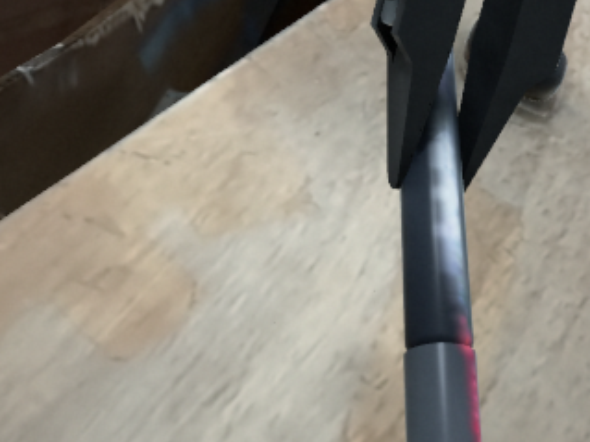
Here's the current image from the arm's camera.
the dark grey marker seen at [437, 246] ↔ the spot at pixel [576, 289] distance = 26.6 centimetres.
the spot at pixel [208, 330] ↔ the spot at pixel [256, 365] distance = 2.2 centimetres.
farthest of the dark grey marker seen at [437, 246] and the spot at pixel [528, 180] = The spot at pixel [528, 180].
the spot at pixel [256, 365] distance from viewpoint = 41.1 centimetres.
